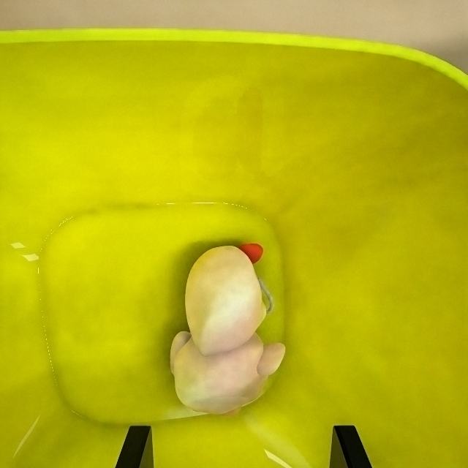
jaw alignment to the pink plush duck near [233, 306] ... left 0.3 centimeters and up 4.2 centimeters
tool-frame planar gripper move to the point at [219, 463] ... left 0.9 centimeters and down 4.3 centimeters
finger alignment to the point at [177, 254] ... left 2.7 centimeters and up 5.2 centimeters
camera-to-pink plush duck near [233, 306] distance ... 13.8 centimeters
claw alignment to the point at [6, 364] ... left 9.4 centimeters and up 1.3 centimeters
depth of the point at [177, 254] ... 16.7 centimeters
